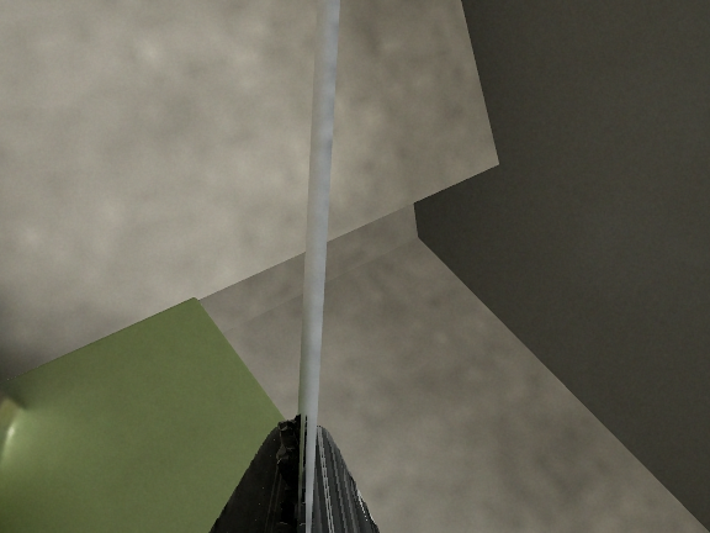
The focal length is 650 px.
Guess how far the point at column 229, row 507 is from the lens.
~0.07 metres
How far is the point at column 94, row 395 located from the point at column 70, row 522?
~0.27 metres
Say the depth of the point at column 14, row 484.
~1.24 metres
Give the depth of the point at column 33, row 400 relative to the camera.
~1.35 metres
Tell me the distance from the viewpoint to the point at column 56, row 427.
~1.33 metres
Not the pixel distance, the real one: how far is the point at column 106, row 433 from the point at column 229, row 507?
~1.41 metres
Tell me the distance from the viewpoint to the point at column 94, row 395.
~1.39 metres
how far apart the point at column 33, row 400 and the point at column 14, row 484
~0.18 metres
